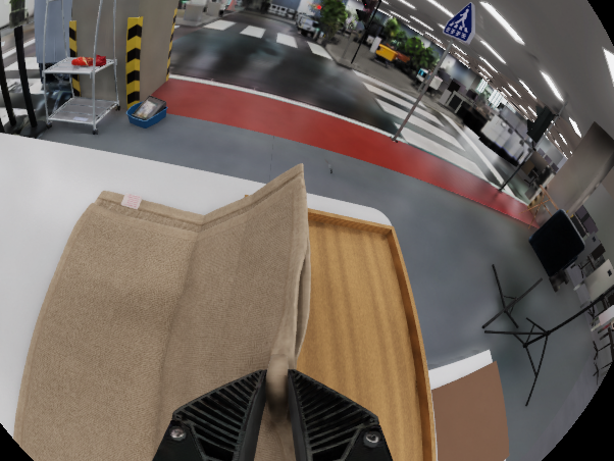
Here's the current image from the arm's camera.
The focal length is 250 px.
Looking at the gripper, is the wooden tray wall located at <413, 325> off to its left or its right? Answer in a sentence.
The lateral correction needed for the wooden tray wall located at <413, 325> is to the right.

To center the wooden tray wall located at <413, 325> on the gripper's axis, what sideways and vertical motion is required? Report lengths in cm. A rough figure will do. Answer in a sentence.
The sideways and vertical offset from the gripper's axis to the wooden tray wall located at <413, 325> is 18 cm to the right and 10 cm down.

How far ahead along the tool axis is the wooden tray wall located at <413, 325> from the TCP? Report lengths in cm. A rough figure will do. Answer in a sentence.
Along the tool axis, the wooden tray wall located at <413, 325> sits beyond the tool tip by 19 cm.

